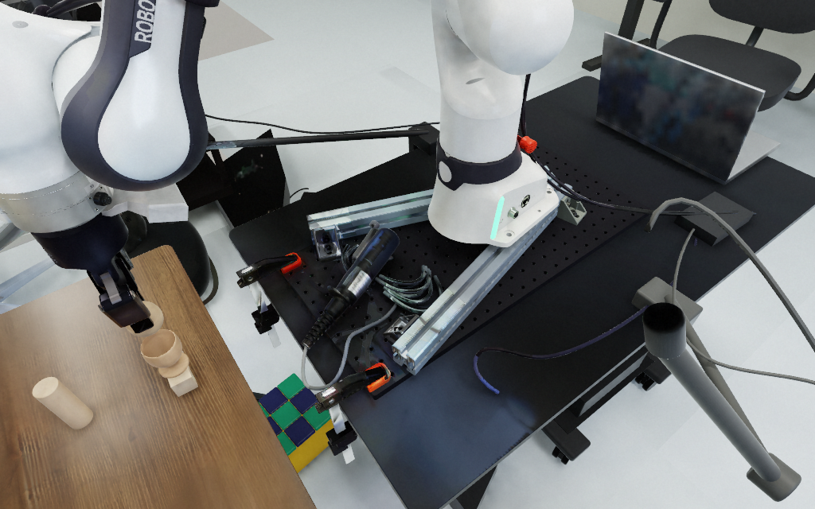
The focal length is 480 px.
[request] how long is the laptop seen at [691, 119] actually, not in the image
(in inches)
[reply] 15.2 in
